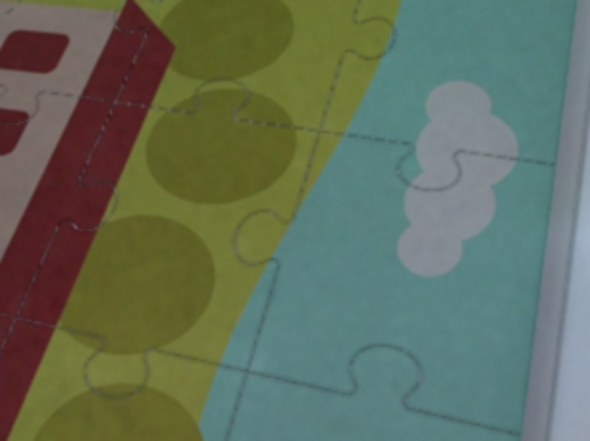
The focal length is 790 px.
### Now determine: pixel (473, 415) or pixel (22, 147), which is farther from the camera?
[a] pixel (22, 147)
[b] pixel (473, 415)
[a]

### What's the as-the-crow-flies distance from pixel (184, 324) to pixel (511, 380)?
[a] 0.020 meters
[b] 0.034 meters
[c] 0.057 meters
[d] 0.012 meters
[c]

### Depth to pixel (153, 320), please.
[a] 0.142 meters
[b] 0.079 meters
[a]

